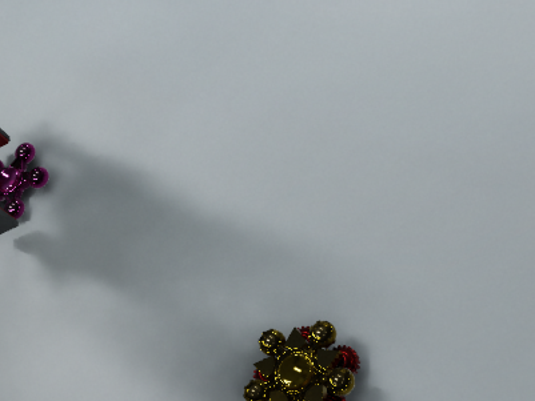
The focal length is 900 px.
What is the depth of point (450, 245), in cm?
59.1
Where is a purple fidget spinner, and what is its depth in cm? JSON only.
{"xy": [12, 191], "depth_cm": 77.3}
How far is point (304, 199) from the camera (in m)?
0.653
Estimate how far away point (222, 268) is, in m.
0.663
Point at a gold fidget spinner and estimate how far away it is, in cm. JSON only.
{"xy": [303, 371], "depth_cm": 57.4}
